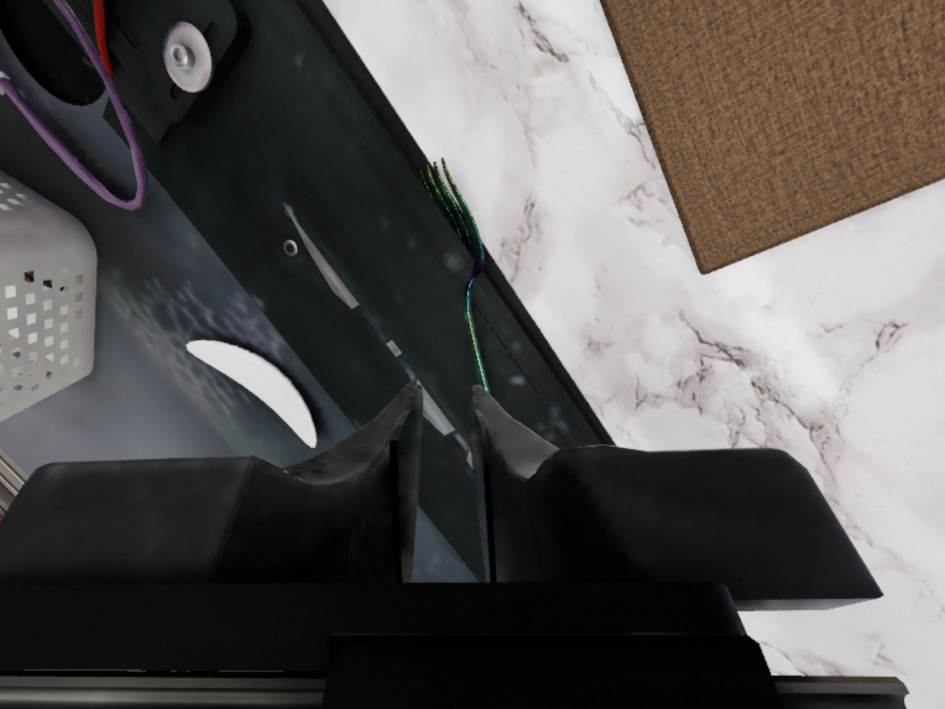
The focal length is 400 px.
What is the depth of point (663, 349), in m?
0.200
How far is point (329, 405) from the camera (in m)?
0.277
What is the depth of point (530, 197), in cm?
19.1
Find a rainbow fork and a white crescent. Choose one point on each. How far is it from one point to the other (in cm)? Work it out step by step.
Rainbow fork: at (476, 241), depth ≈ 20.3 cm
White crescent: at (220, 353), depth ≈ 27.0 cm
Difference in the image plane ≈ 17.6 cm
Depth difference = 27.0 - 20.3 = 6.7 cm
Distance = √(difference in the image plane² + depth difference²) = √(17.6² + 6.7²) = 18.8 cm
